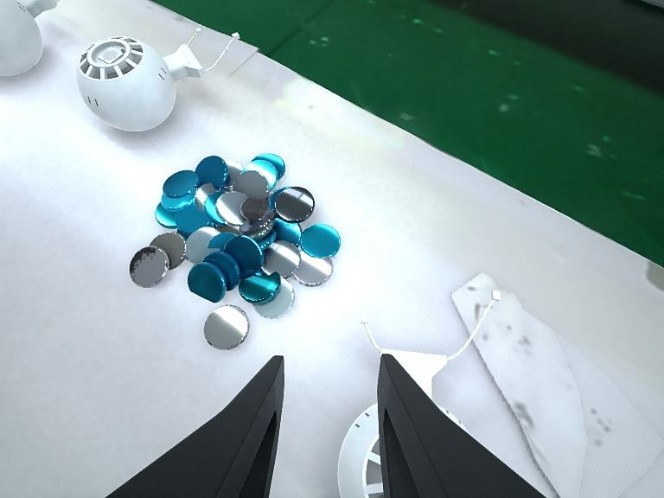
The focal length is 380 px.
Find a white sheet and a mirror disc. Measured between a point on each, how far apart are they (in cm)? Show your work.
White sheet: pixel (579, 434), depth ≈ 20.3 cm
Mirror disc: pixel (318, 234), depth ≈ 25.6 cm
Gap in the image plane ≈ 17.7 cm
Depth gap = 25.6 − 20.3 = 5.3 cm
Distance = √(gap in the image plane² + depth gap²) = √(17.7² + 5.3²) = 18.5 cm
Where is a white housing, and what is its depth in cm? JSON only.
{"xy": [130, 100], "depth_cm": 26.3}
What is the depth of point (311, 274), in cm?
24.4
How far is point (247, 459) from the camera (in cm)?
7.1
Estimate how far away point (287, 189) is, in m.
0.261
